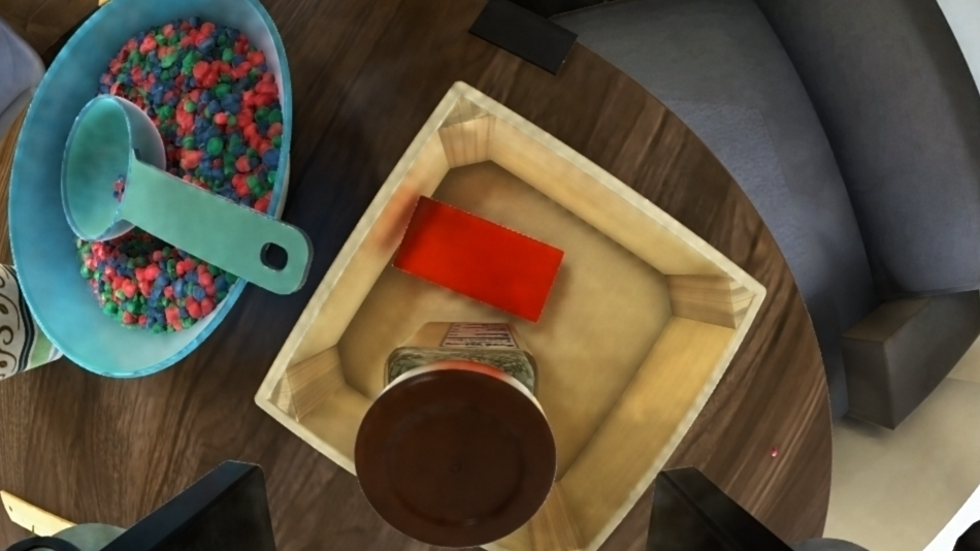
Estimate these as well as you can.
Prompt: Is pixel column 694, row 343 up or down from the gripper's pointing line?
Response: up

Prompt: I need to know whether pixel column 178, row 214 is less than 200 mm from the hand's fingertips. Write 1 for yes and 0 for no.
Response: 1

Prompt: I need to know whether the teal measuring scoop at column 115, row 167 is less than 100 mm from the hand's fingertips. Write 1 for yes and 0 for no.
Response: 0

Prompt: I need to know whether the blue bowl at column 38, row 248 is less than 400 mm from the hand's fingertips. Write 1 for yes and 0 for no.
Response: 1

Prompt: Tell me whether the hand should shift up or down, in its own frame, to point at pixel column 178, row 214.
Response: up

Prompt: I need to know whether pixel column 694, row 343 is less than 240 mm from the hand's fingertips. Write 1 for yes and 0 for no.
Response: 1

